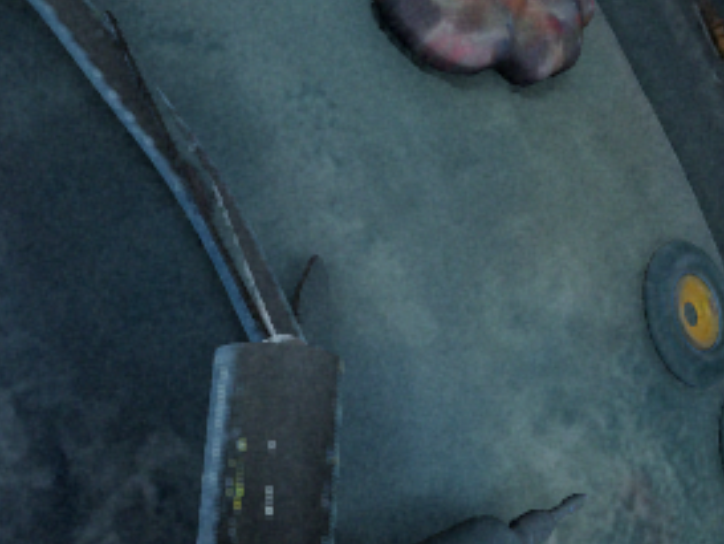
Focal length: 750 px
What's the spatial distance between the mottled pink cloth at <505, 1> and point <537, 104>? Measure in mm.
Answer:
75 mm
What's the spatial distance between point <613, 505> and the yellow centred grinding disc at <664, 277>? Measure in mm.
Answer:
143 mm
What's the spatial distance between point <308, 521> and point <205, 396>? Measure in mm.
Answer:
165 mm
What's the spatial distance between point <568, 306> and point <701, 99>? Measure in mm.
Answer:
1399 mm
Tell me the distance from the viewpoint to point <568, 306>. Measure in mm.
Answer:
393 mm
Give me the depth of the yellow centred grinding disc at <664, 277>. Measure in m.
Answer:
0.430 m
